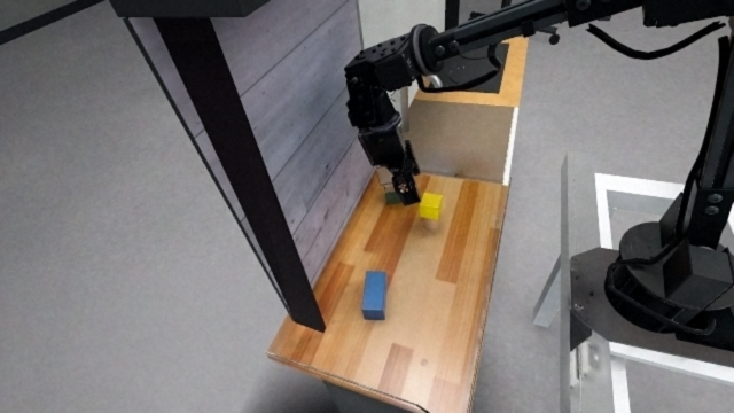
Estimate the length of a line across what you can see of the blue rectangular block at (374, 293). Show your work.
Real size ~ 6.6 cm
Endpoints: (373, 320), (376, 270)
Apparent size = sqrt((376 - 373)**2 + (320 - 270)**2) = 50 px
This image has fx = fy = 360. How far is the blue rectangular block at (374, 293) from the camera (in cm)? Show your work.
Distance from the camera = focal length * real size / apparent size = 360 * 6.6 / 50 = 47.5 cm
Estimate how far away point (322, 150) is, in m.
0.483
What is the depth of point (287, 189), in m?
0.417
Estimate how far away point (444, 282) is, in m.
0.512
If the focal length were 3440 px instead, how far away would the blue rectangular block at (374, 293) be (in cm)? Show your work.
Distance from the camera = focal length * real size / apparent size = 3440 * 6.6 / 50 = 454.1 cm
